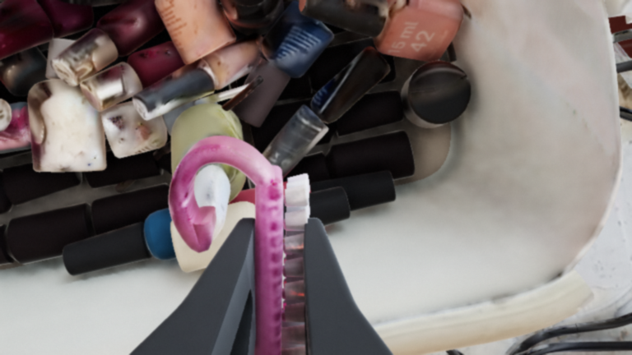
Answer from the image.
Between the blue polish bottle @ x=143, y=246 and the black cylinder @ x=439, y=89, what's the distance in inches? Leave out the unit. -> 6.0
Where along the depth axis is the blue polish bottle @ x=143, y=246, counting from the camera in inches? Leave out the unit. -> 10.4
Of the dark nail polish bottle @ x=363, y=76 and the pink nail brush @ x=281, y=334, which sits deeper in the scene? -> dark nail polish bottle
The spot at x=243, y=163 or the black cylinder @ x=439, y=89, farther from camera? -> black cylinder @ x=439, y=89
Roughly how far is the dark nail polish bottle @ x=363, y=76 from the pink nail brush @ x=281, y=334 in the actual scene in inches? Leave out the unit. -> 6.6
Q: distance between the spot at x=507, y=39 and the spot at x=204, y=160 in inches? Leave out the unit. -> 6.2
